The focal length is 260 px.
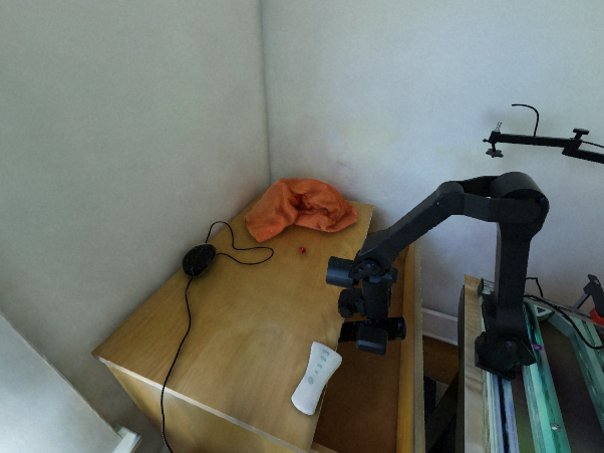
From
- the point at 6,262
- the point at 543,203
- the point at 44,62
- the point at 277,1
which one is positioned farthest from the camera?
the point at 277,1

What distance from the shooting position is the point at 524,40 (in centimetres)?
63.3

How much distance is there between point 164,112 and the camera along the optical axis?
0.612 metres

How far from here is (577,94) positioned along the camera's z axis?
0.654 metres

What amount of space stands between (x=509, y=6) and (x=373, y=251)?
792mm

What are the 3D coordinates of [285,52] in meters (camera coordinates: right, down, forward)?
(-0.055, -0.650, 0.892)

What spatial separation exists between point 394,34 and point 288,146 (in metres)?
0.566

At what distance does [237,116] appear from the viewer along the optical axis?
2.870 feet

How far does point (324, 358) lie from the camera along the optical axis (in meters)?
0.542

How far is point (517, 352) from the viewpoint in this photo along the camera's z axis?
1.443 feet

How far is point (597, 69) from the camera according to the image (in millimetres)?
610

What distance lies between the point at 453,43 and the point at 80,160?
38.80 inches

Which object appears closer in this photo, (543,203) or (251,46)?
(543,203)

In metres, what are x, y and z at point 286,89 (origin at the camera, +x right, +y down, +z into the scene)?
(-0.054, -0.549, 0.969)

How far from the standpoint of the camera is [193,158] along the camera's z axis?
0.737 metres

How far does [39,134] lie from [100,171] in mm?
108

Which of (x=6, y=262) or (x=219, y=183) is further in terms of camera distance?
(x=219, y=183)
